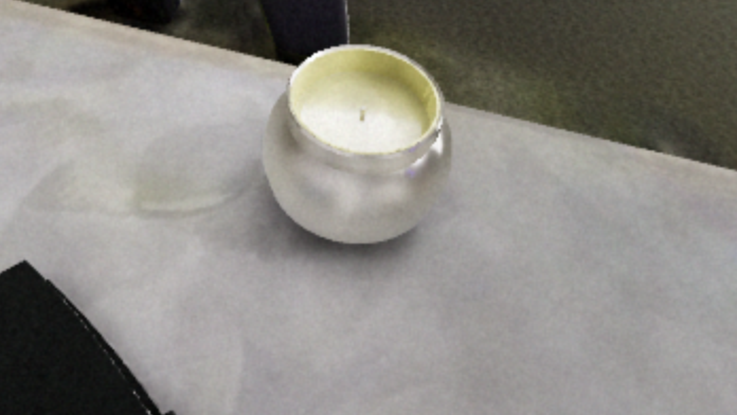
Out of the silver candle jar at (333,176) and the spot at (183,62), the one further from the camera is the spot at (183,62).
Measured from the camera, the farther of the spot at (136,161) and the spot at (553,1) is the spot at (553,1).
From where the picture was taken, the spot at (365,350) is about 18.3cm away.
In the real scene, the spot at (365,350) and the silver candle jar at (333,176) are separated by 7.3cm, point to point.
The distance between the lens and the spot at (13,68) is 24.5cm.
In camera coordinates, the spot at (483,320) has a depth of 19.7cm.
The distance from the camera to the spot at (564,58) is 106.0cm.
